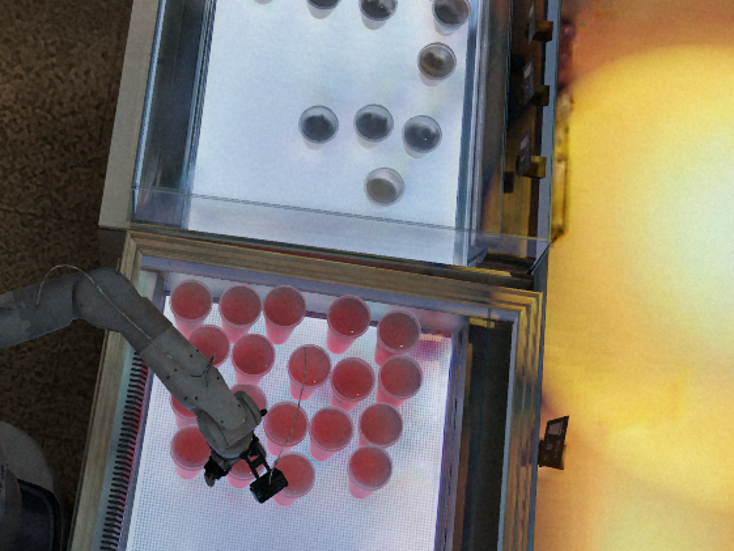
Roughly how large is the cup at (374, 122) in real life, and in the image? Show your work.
Physical size ≈ 9.7 cm
Opposite edges: (357, 140), (387, 110)
Apparent size = √((387 − 357)² + (140 − 110)²) = 42 px
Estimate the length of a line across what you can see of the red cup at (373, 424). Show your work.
Physical size ≈ 8.9 cm
Opposite edges: (358, 423), (402, 427)
Apparent size = √((402 − 358)² + (427 − 423)²) = 44 px
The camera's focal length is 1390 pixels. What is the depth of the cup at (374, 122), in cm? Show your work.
Depth = focal length × physical size / apparent size = 1390 × 9.7 / 42 = 321.0 cm
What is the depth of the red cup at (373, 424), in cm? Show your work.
Depth = focal length × physical size / apparent size = 1390 × 8.9 / 44 = 281.2 cm
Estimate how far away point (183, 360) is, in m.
2.452
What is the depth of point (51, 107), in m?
3.848
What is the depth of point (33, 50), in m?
3.906
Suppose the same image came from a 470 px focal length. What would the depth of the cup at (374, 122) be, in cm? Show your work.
Depth = focal length × physical size / apparent size = 470 × 9.7 / 42 = 108.5 cm
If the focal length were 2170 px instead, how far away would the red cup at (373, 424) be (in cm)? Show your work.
Depth = focal length × physical size / apparent size = 2170 × 8.9 / 44 = 438.9 cm
